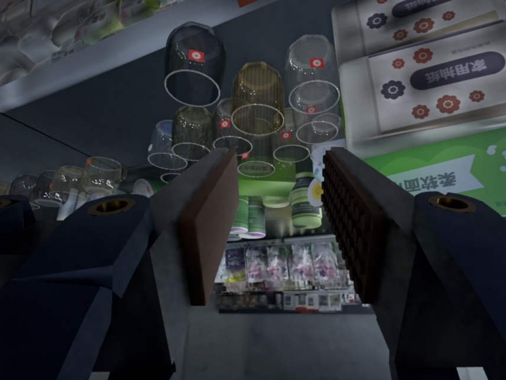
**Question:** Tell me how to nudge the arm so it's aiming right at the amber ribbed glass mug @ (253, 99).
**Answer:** left 0.04 m and up 0.01 m

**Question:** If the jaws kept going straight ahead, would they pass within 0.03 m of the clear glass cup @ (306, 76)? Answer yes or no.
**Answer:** no

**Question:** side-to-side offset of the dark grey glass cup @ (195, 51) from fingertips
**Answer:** left 0.11 m

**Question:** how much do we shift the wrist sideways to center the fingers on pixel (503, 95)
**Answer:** right 0.20 m

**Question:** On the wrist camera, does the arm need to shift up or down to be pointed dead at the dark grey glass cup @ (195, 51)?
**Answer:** up

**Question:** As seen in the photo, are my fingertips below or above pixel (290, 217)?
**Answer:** above

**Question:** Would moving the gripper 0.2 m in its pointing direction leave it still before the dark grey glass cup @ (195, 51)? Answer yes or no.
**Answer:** yes

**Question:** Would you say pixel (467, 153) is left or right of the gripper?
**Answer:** right

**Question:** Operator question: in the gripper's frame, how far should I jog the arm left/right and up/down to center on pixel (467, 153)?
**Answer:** right 0.18 m and down 0.03 m

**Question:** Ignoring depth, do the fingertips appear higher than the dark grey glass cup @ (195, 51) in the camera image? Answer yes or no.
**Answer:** no

